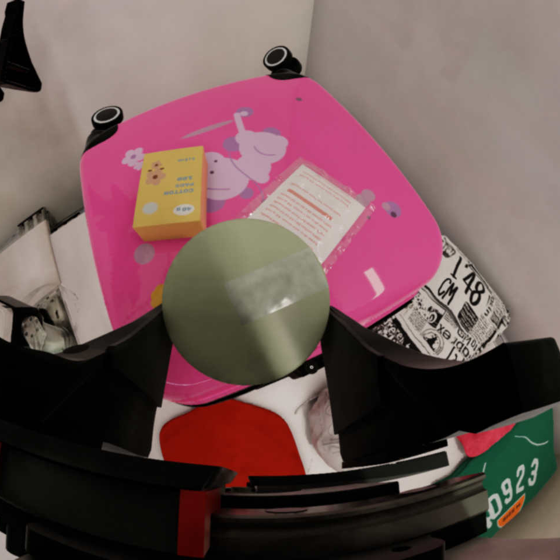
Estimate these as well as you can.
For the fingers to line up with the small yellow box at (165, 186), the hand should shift 8.1 cm to the left.
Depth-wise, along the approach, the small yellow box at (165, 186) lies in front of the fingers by 15.4 cm.
